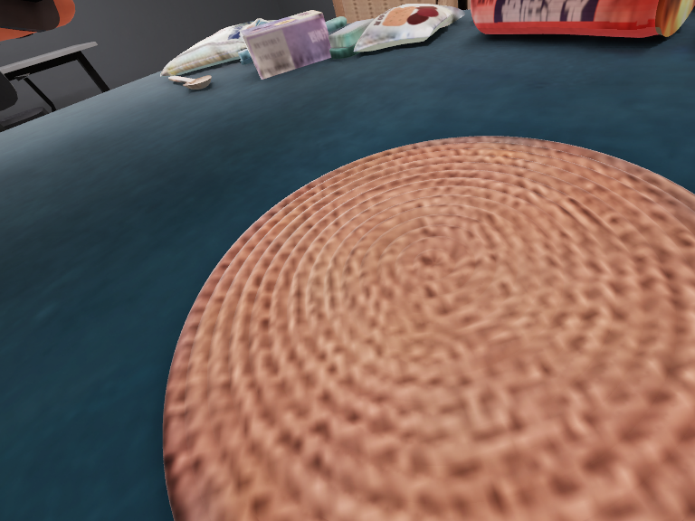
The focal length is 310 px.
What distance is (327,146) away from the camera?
0.190 metres

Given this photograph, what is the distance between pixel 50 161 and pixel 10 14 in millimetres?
280

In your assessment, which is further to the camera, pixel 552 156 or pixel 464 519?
pixel 552 156

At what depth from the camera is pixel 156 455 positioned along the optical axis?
0.278 feet

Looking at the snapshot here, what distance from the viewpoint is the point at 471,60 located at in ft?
0.775

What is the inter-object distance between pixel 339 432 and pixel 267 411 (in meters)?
0.019

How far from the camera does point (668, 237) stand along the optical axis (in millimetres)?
73

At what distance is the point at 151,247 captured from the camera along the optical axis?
0.160 m

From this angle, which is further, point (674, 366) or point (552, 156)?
point (552, 156)

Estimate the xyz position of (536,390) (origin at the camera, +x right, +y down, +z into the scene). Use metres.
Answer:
(0.039, 0.027, 0.059)

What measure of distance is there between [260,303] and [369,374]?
0.045 metres

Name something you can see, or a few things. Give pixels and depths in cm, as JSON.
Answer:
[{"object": "white snack packet", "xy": [411, 31], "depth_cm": 30.3}]

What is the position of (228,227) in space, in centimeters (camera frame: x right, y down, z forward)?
(-5.2, -1.5, 15.4)

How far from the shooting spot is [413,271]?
93 millimetres

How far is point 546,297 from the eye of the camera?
72 mm

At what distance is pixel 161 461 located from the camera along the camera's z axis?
8.3cm

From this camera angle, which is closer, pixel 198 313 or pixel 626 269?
pixel 626 269
